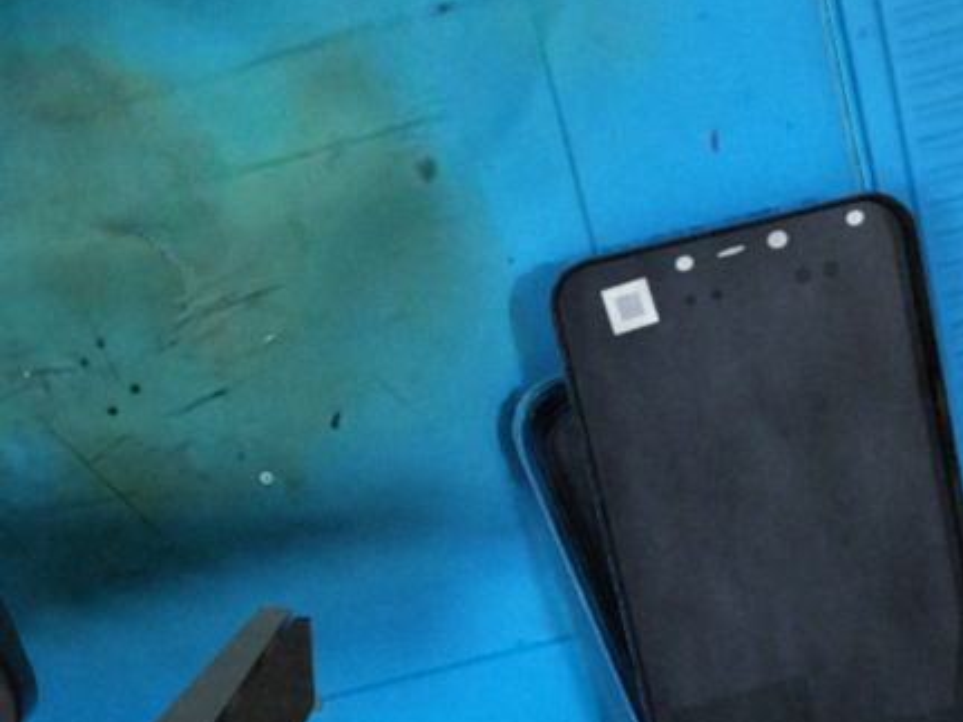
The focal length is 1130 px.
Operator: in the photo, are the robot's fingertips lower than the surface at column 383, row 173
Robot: yes
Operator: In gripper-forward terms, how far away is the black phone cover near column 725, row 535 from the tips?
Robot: 9.7 cm
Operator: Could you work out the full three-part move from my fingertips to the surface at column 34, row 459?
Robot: 12.9 cm left, then 0.0 cm up, then 11.1 cm forward
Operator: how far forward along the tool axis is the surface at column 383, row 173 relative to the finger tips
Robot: 11.1 cm
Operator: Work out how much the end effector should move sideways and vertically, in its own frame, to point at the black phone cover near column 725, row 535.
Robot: 2.5 cm right, then 1.3 cm down
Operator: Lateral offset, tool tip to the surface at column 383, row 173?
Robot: 4.8 cm left
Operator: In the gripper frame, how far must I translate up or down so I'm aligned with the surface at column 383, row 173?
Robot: 6.3 cm up
